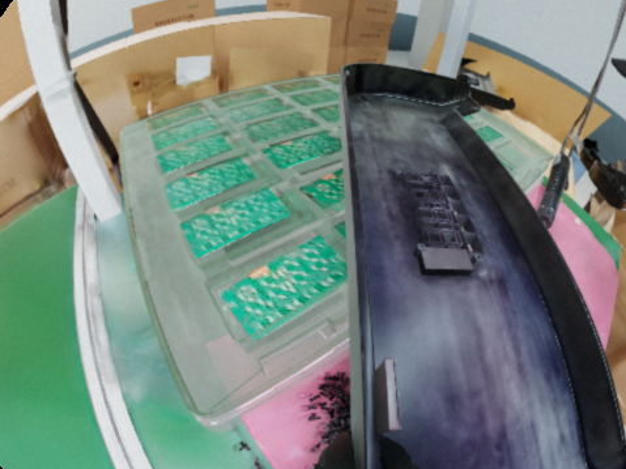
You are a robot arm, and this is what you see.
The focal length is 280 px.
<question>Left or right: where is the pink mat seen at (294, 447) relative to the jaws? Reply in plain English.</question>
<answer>The lateral correction needed for the pink mat seen at (294, 447) is to the left.</answer>
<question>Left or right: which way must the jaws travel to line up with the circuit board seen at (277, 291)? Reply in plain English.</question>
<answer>Aligning the TCP with the circuit board seen at (277, 291) requires a shift to the left.</answer>
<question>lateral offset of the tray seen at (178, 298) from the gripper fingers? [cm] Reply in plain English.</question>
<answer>Seen from the wrist camera, the tray seen at (178, 298) is offset from the fingertips by 11.6 cm to the left.</answer>
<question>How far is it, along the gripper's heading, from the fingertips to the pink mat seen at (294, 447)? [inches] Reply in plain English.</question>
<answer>Measured along the approach axis, the fingertips are short of the pink mat seen at (294, 447) by 3.4 in.</answer>
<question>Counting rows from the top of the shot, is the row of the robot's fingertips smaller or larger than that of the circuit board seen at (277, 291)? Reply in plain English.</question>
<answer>The row number is larger for the robot's fingertips.</answer>
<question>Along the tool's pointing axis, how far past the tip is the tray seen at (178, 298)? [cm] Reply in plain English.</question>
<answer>Moving straight along its axis, the tool tip reaches the level of the tray seen at (178, 298) after 8.9 cm.</answer>
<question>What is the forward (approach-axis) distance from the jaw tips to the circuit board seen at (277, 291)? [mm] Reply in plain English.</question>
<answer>To be level with the circuit board seen at (277, 291), the gripper must still advance 111 mm.</answer>
